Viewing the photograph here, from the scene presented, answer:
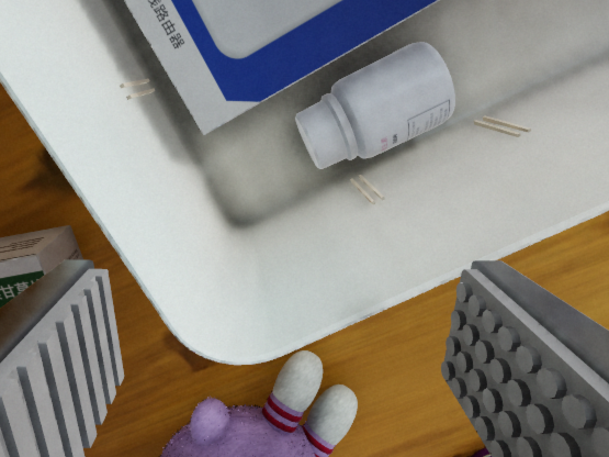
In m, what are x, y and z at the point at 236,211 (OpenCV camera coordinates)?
(-0.033, -0.008, 0.183)

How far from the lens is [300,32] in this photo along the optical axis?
13.0 cm

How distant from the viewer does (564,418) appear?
0.045 meters

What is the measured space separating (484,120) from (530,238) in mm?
88

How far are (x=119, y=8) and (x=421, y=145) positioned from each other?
0.138 metres

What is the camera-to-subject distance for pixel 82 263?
59mm

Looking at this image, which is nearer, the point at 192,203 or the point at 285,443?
the point at 192,203

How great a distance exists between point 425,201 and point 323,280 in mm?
47

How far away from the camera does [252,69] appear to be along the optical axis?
5.16 inches

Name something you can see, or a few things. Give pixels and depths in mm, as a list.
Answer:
- purple plush toy (279, 456): 192 mm
- white pill bottle (380, 108): 143 mm

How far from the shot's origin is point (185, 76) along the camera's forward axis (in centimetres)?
12.8

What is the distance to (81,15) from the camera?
0.117m

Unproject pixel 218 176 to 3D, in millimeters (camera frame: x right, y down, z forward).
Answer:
(-40, -24, 175)

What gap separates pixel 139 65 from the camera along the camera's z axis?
150 millimetres

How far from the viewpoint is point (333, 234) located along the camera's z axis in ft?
0.485

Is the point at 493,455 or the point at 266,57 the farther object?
the point at 266,57

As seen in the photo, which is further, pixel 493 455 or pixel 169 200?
pixel 169 200

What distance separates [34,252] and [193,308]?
8.3 centimetres
